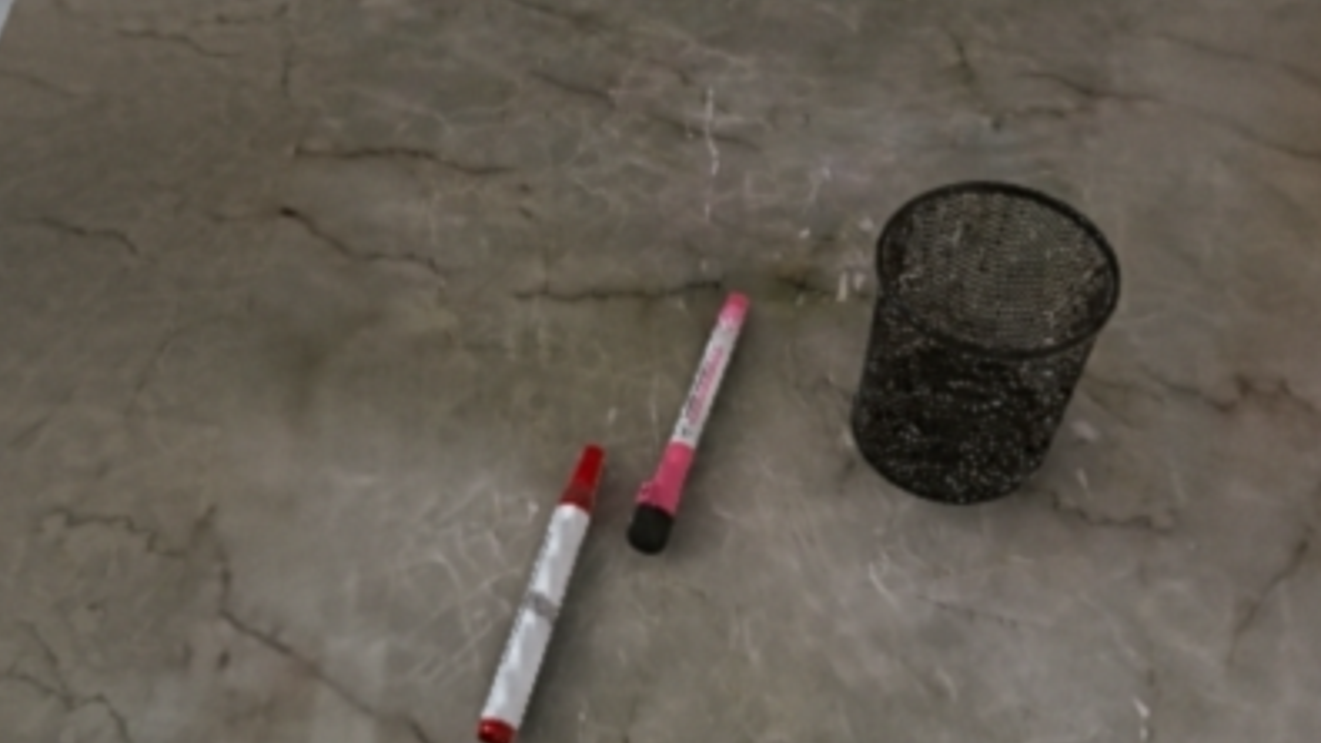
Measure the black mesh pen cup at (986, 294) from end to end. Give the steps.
Physical size ≈ 12.7 cm
Edge pixels: (896, 484), (1036, 191)
Size in the image = √((1036 − 896)² + (484 − 191)²) = 325 px
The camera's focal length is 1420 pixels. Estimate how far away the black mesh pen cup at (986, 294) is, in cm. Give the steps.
Depth = focal length × physical size ÷ size in the image = 1420 × 12.7 ÷ 325 = 55.5 cm
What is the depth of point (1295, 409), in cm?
60.8
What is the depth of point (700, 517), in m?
0.58
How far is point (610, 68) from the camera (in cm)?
74.9
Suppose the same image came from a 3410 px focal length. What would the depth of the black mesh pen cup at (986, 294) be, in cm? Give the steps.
Depth = focal length × physical size ÷ size in the image = 3410 × 12.7 ÷ 325 = 133.3 cm
